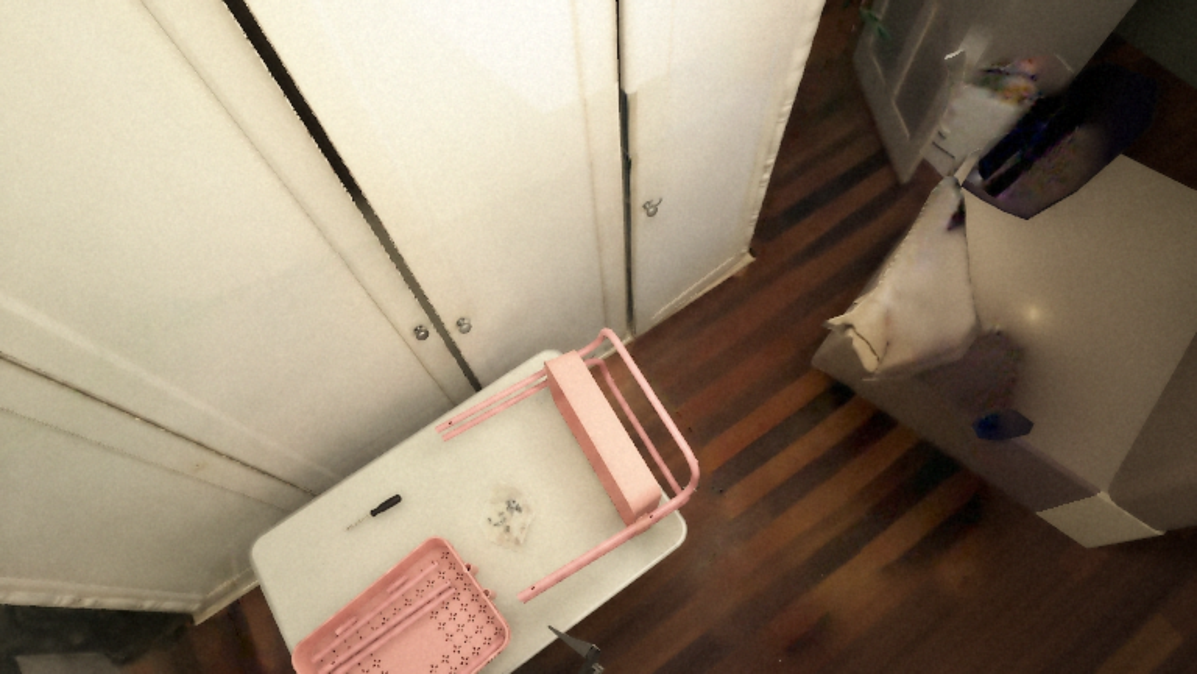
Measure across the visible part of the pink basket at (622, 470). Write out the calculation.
Physical span ≈ 41.6 cm
Edges: (556, 357), (652, 522)
Apparent span = √((652 - 556)² + (522 - 357)²) = 191 px
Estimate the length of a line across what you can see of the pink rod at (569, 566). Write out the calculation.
Physical span ≈ 28.7 cm
Edges: (517, 598), (635, 526)
Apparent span = √((635 - 517)² + (598 - 526)²) = 138 px
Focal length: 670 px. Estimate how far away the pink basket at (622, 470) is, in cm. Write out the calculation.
Distance = focal length × physical span / apparent span = 670 × 41.6 / 191 = 145.9 cm
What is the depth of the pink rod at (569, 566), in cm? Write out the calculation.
Distance = focal length × physical span / apparent span = 670 × 28.7 / 138 = 139.3 cm
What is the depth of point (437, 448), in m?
1.724
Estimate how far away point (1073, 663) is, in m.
2.059
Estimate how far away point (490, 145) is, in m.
1.221
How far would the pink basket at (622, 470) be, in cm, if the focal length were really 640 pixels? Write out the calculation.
Distance = focal length × physical span / apparent span = 640 × 41.6 / 191 = 139.4 cm
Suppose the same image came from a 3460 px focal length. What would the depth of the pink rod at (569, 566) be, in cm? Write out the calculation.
Distance = focal length × physical span / apparent span = 3460 × 28.7 / 138 = 719.6 cm
